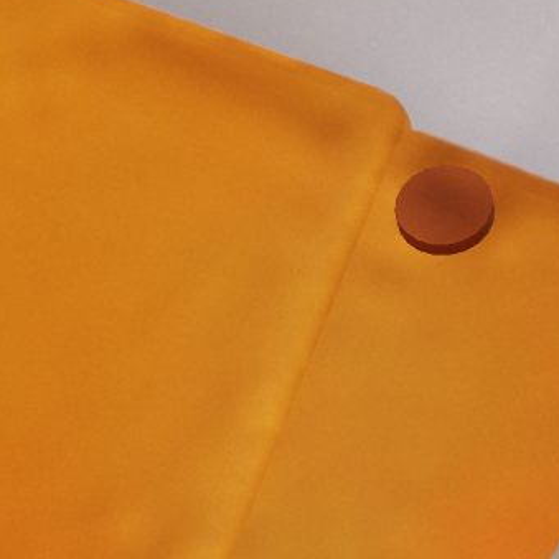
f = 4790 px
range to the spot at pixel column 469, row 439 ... 56.1 cm
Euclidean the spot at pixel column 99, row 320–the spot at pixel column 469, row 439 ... 4.8 cm
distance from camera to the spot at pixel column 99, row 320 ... 57.5 cm
